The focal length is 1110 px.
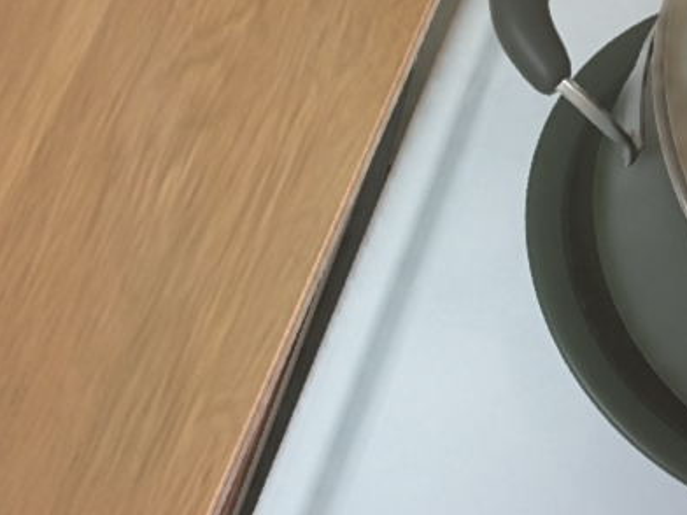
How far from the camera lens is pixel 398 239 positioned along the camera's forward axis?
0.365 m

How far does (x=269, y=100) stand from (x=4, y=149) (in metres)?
0.085

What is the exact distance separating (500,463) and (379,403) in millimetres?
42

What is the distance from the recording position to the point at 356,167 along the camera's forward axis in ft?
1.164

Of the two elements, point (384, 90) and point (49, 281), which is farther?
point (384, 90)

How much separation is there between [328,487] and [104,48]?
0.158 m

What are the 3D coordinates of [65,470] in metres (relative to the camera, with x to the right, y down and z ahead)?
(-0.080, 0.061, 0.324)

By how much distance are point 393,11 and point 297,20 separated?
0.033 m

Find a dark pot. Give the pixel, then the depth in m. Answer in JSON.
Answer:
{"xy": [658, 293], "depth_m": 0.306}

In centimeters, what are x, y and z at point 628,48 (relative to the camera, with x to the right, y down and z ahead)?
(10.3, -7.6, 39.9)

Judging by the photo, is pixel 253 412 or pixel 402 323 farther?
pixel 402 323

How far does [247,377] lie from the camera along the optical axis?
335 millimetres

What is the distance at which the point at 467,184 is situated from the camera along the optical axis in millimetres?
381

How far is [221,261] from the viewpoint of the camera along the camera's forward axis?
344 mm

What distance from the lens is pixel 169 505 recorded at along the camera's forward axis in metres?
0.323

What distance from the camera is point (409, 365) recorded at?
1.181ft

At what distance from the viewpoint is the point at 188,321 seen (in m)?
0.338

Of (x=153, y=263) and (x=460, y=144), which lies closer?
(x=153, y=263)
